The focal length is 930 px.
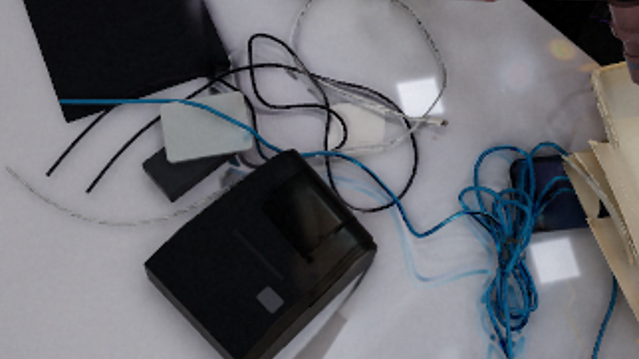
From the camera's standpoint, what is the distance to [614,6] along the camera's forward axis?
0.718 meters

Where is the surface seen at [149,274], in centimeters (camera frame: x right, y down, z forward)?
(-15.9, 8.9, 87.5)

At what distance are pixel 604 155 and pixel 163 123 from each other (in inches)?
17.01

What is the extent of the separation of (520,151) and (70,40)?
1.597ft

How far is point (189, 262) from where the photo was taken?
849 millimetres

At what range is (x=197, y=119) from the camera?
0.938 m

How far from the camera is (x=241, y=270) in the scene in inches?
33.06

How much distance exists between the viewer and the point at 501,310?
0.880 meters

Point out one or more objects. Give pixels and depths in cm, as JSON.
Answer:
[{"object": "black receipt printer", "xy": [264, 233], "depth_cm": 85.4}]

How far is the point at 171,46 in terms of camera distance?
0.996 m

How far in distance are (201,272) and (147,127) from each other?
0.192 metres

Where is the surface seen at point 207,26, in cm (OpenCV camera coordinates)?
(-12.0, -16.4, 100.6)

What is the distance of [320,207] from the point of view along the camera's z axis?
33.61 inches

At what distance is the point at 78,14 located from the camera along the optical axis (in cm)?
100.9
